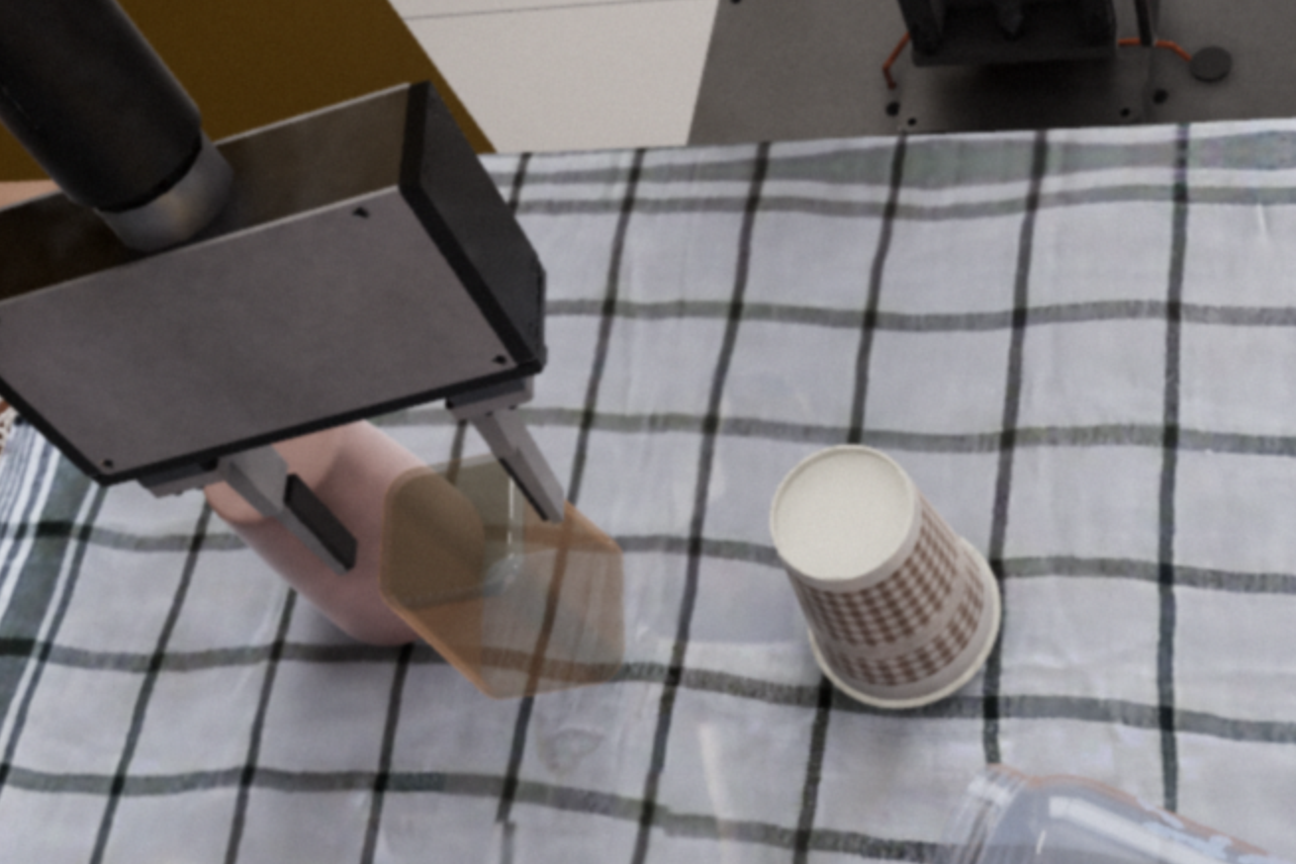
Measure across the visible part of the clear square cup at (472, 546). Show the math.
Physical span ≈ 11.5 cm
Edge pixels: (396, 476), (611, 675)
Apparent span = √((611 − 396)² + (675 − 476)²) = 293 px
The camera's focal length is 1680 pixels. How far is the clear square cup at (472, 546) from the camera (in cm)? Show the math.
Distance = focal length × physical span ÷ apparent span = 1680 × 11.5 ÷ 293 = 65.9 cm
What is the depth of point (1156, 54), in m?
1.170
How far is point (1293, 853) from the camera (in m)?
0.553
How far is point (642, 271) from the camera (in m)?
0.745
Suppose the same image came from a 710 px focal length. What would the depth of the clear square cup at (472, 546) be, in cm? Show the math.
Distance = focal length × physical span ÷ apparent span = 710 × 11.5 ÷ 293 = 27.9 cm
